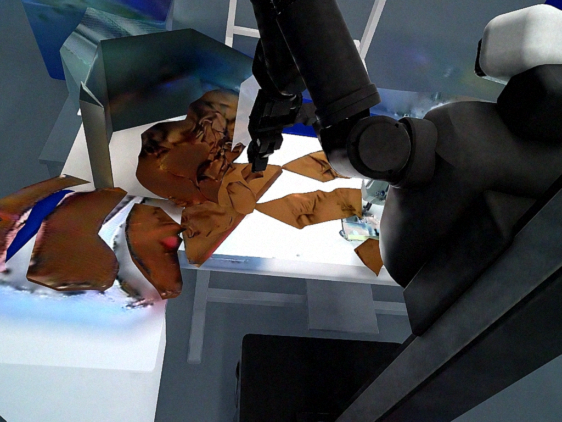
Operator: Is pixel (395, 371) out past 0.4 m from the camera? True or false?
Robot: true
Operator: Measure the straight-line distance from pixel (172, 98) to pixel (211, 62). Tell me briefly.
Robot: I get 0.17 m.
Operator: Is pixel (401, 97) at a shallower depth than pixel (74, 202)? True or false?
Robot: false
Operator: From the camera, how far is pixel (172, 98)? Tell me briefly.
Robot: About 1.37 m from the camera.
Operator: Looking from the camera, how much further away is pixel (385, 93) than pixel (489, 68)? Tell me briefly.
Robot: 1.59 m.
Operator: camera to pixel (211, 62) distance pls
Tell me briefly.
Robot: Estimated at 1.30 m.
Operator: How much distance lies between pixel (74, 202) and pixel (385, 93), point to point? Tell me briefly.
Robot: roughly 1.66 m
